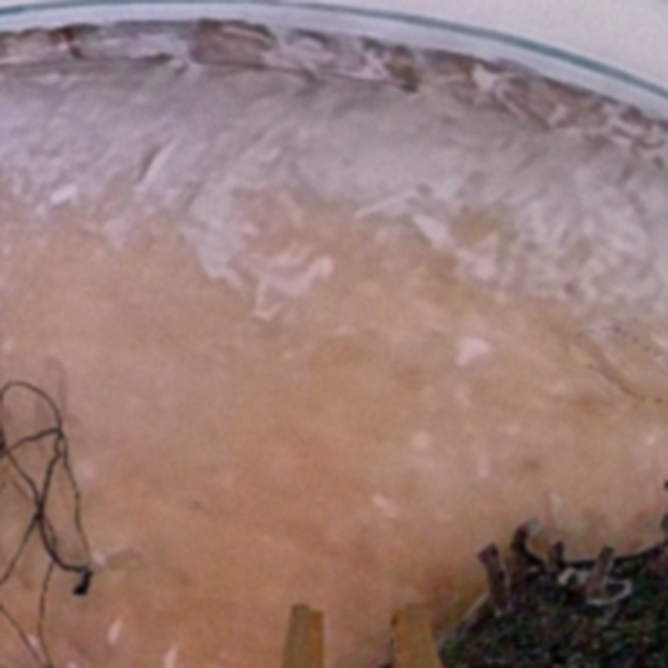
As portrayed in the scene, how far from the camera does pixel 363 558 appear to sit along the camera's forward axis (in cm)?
23.5

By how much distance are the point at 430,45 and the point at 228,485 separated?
0.22 meters

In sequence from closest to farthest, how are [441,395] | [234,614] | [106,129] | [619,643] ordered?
[619,643] < [234,614] < [441,395] < [106,129]

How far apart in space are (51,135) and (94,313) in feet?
0.37

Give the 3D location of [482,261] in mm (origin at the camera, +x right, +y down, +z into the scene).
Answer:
(71, -37, 272)

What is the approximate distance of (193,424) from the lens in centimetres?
24.6

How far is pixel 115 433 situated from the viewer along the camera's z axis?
0.24 metres

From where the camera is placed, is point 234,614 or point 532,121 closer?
point 234,614

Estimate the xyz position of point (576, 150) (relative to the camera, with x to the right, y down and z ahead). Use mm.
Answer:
(133, -107, 293)

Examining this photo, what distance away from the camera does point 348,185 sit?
278mm

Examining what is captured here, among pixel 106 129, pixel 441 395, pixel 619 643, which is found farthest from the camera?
pixel 106 129

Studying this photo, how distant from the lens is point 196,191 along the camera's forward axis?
0.897 feet

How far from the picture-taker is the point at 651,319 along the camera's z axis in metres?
0.27

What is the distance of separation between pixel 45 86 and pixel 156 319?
16.9 cm

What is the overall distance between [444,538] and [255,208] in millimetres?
177

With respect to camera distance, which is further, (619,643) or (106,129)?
(106,129)

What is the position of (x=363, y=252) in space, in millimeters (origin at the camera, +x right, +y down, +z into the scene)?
(14, -39, 269)

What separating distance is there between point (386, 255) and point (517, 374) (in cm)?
8.3

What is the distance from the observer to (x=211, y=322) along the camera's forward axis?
10.14 inches

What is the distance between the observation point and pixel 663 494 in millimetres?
249

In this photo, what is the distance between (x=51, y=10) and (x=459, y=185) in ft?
0.75

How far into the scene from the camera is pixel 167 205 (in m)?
0.27

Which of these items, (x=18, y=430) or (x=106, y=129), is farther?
(x=106, y=129)
